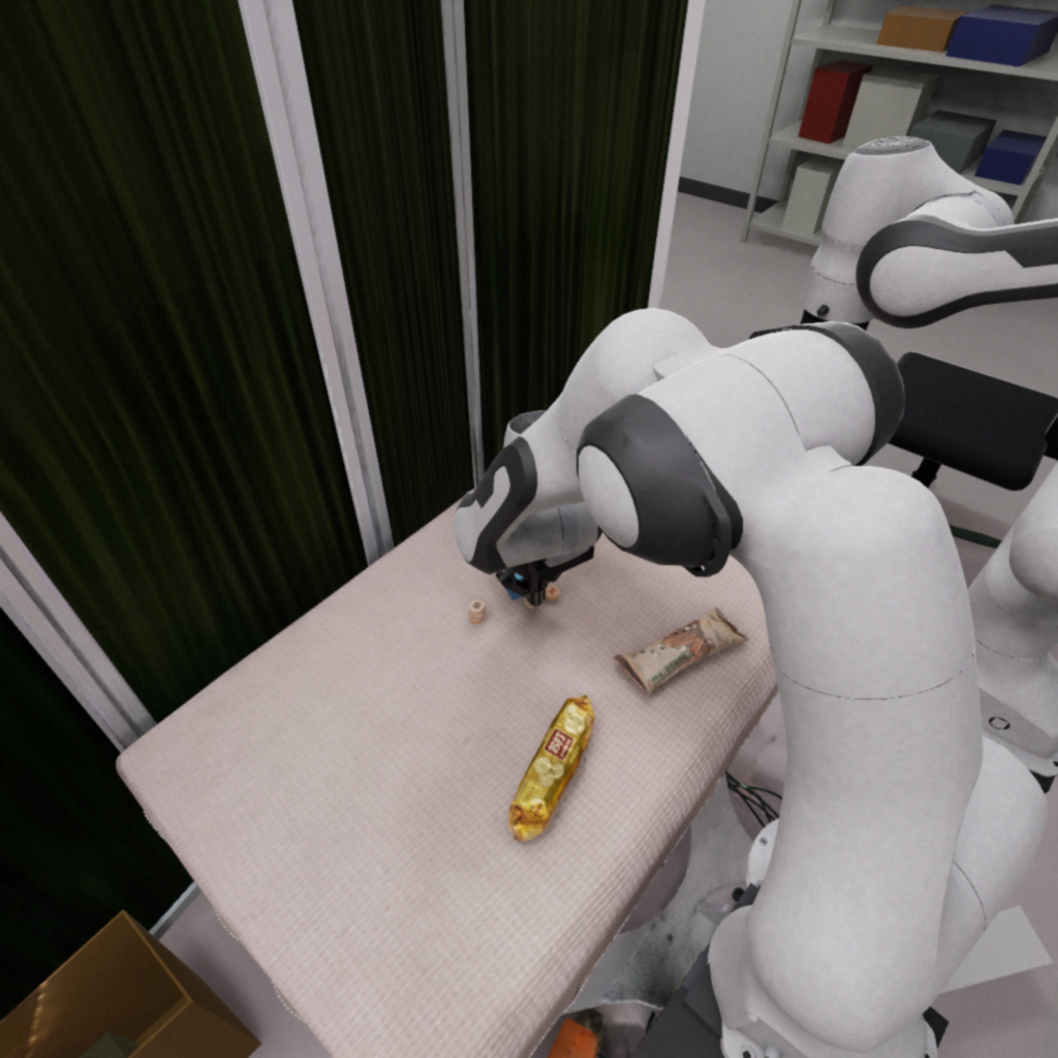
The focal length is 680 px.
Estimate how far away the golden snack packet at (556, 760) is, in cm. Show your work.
True size ≈ 20.2 cm
Edge pixels: (515, 839), (589, 699)
Apparent size = √((589 − 515)² + (839 − 699)²) = 158 px
Distance from the camera = focal length × true size / apparent size = 680 × 20.2 / 158 = 86.9 cm
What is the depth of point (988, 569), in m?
0.826
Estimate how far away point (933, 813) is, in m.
0.384
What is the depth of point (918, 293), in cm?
62.1
